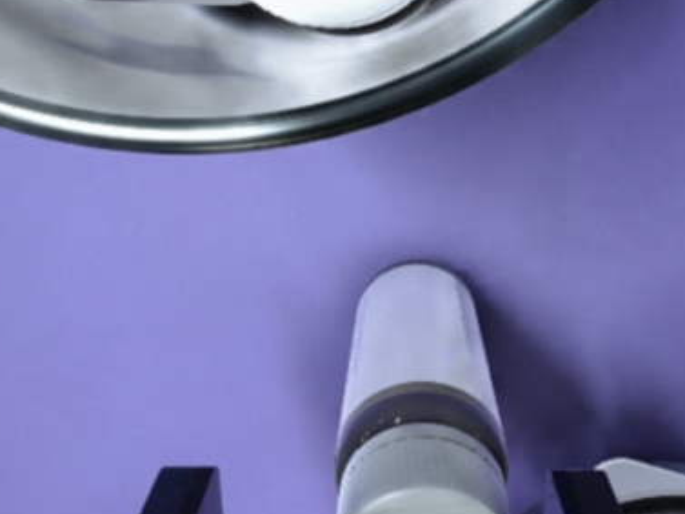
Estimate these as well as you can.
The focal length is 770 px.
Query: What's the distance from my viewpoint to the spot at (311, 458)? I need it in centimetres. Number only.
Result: 17.5
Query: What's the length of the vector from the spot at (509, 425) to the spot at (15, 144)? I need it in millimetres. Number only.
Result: 118
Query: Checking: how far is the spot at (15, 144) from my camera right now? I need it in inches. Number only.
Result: 6.2
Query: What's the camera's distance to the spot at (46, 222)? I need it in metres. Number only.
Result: 0.161
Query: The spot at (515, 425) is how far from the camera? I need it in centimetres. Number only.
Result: 16.9
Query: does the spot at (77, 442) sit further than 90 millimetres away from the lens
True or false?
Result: true
